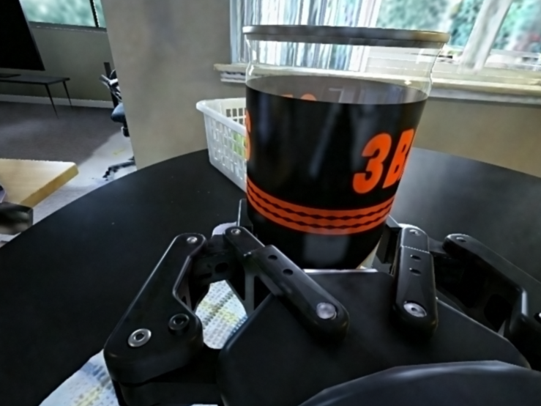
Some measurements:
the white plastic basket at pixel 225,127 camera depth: 53 cm.
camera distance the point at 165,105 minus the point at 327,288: 84 cm.
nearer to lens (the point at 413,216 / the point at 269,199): The point at 269,199.
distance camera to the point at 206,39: 83 cm.
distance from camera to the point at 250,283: 10 cm.
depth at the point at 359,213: 10 cm.
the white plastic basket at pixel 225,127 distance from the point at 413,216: 38 cm.
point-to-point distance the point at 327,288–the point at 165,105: 100 cm.
